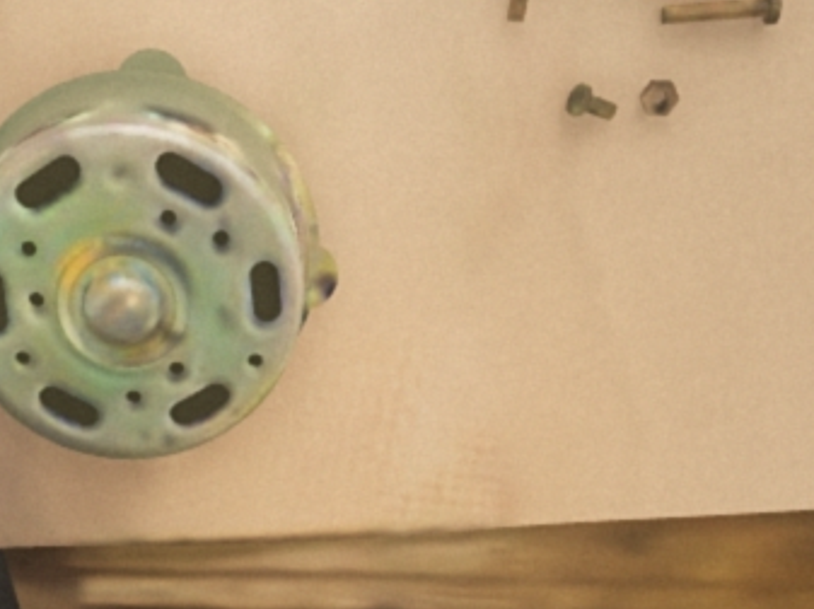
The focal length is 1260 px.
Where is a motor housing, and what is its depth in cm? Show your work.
Pixel: (121, 274)
Edges: (19, 422), (242, 104)
Size in pixels = √((242 − 19)² + (422 − 104)²) = 388 px
Physical size ≈ 8.4 cm
Distance from the camera = focal length × physical size / size in pixels = 1260 × 8.4 / 388 = 27.3 cm
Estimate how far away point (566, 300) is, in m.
0.292
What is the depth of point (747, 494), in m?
0.315
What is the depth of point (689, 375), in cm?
30.0
